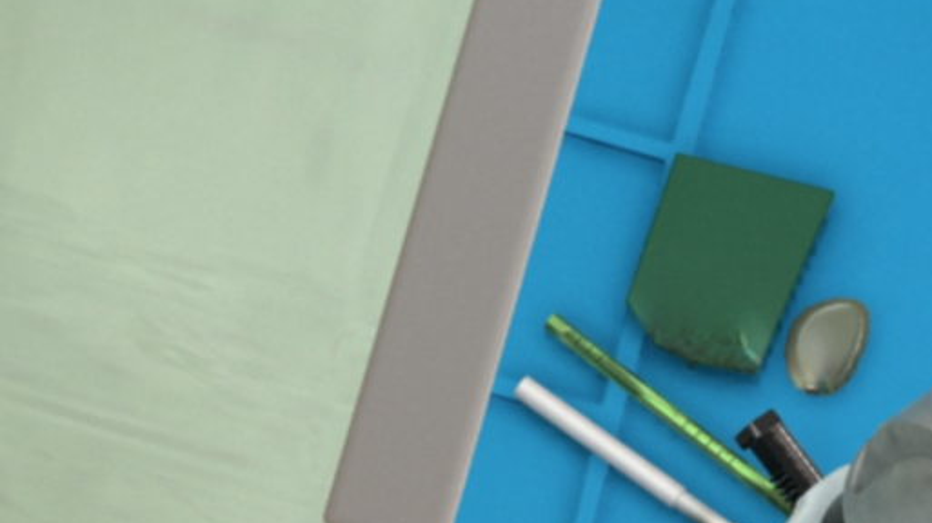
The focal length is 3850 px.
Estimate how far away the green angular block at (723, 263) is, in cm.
138.8
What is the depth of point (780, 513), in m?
1.322
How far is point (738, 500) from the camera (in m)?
1.323
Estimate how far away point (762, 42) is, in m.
1.370
